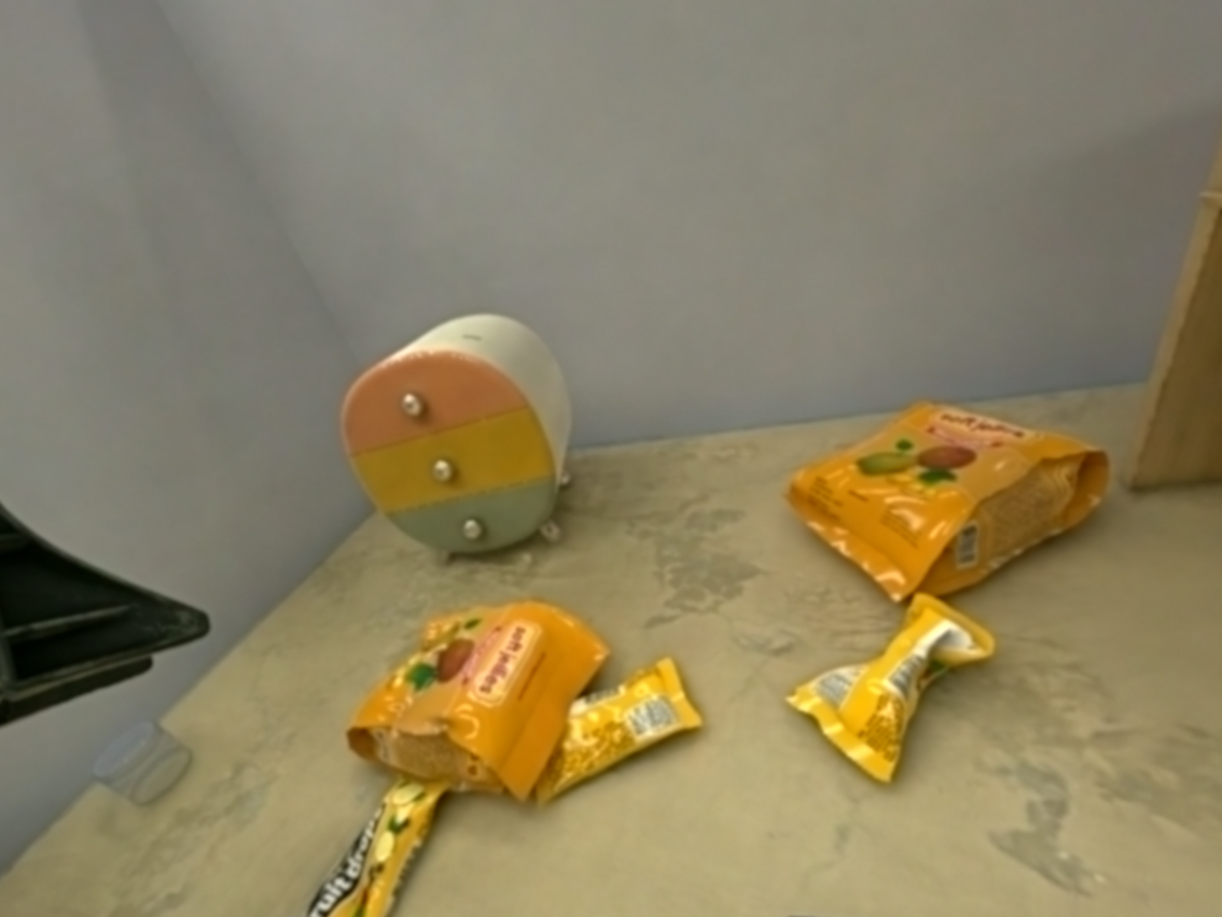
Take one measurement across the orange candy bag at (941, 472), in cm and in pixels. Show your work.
Real size ≈ 15.3 cm
Opposite edges: (906, 410), (996, 567)
Apparent size = √((996 - 906)² + (567 - 410)²) = 181 px
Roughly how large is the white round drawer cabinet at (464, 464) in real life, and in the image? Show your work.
Real size ≈ 26.0 cm
Opposite edges: (439, 326), (480, 550)
Apparent size = √((480 - 439)² + (550 - 326)²) = 228 px
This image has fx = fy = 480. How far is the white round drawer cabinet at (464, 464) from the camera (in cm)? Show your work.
Depth = focal length · real size / apparent size = 480 · 26.0 / 228 = 54.7 cm
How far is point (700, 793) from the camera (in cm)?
30.0
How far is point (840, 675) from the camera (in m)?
0.303
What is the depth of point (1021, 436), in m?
0.352
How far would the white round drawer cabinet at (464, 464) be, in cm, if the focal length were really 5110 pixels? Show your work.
Depth = focal length · real size / apparent size = 5110 · 26.0 / 228 = 582.7 cm
